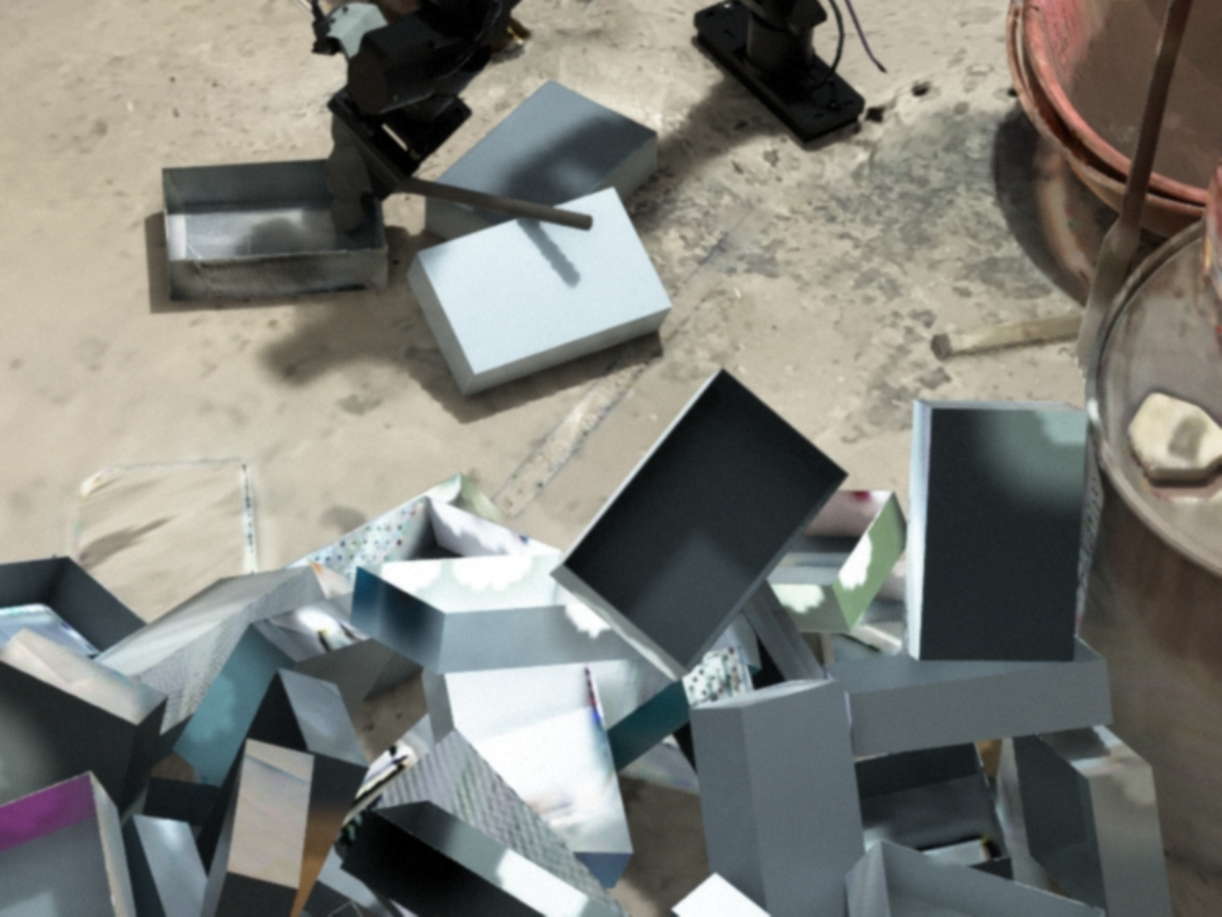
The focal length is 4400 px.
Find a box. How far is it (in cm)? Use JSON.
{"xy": [733, 510], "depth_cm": 339.1}
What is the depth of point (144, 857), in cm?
324.3
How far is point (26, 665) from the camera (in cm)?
329.6
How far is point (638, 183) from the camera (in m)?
4.16
